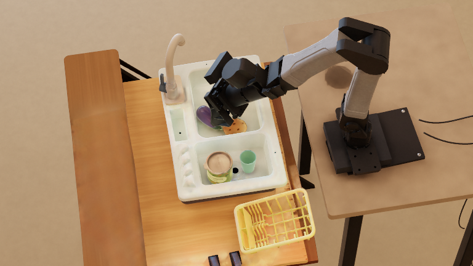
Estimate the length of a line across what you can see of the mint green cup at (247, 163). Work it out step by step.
Physical span ≈ 5.7 cm
Edges: (247, 150), (247, 173)
Span in the image = 173 - 150 = 23 px
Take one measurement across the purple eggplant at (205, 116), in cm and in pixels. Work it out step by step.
Physical span ≈ 6.5 cm
Edges: (199, 106), (213, 128)
Span in the image = √((213 - 199)² + (128 - 106)²) = 26 px
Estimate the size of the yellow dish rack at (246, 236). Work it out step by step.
Physical span ≈ 18.2 cm
Edges: (237, 231), (311, 212)
Span in the image = √((311 - 237)² + (231 - 212)²) = 76 px
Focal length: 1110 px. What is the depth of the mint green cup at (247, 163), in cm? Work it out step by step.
Distance from the camera = focal length × physical span / span in the image = 1110 × 5.7 / 23 = 275.1 cm
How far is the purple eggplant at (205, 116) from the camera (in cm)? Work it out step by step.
Distance from the camera = focal length × physical span / span in the image = 1110 × 6.5 / 26 = 277.5 cm
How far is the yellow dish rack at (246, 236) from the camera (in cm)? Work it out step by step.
Distance from the camera = focal length × physical span / span in the image = 1110 × 18.2 / 76 = 265.8 cm
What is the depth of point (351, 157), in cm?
274.7
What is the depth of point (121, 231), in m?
2.57
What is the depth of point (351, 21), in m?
2.45
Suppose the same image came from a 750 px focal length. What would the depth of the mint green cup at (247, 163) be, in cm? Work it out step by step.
Distance from the camera = focal length × physical span / span in the image = 750 × 5.7 / 23 = 185.9 cm
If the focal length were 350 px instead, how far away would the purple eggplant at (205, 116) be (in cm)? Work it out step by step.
Distance from the camera = focal length × physical span / span in the image = 350 × 6.5 / 26 = 87.5 cm
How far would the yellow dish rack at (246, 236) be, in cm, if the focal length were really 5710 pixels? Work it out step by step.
Distance from the camera = focal length × physical span / span in the image = 5710 × 18.2 / 76 = 1367.4 cm
